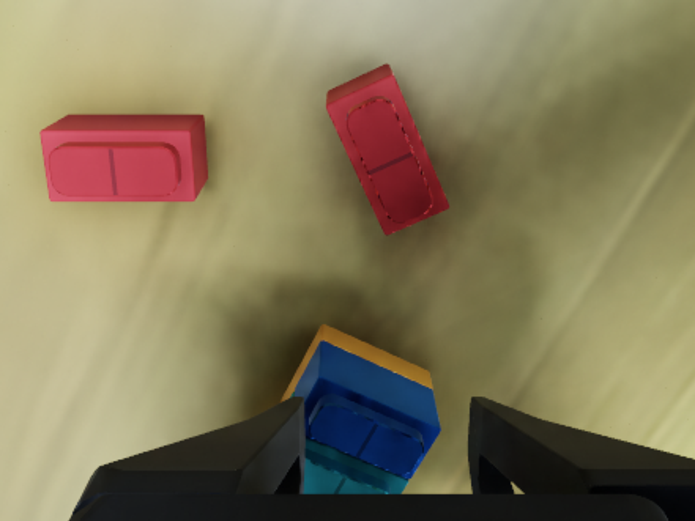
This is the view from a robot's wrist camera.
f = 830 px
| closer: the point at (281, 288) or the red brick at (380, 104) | The red brick at (380, 104) |
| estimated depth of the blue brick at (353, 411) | 0.182 meters |
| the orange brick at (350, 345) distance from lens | 0.207 meters |
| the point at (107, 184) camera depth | 0.174 meters |
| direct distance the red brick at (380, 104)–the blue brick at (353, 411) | 0.067 meters |
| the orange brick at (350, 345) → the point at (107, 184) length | 0.071 meters |
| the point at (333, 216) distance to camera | 0.202 meters |
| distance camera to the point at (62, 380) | 0.216 meters |
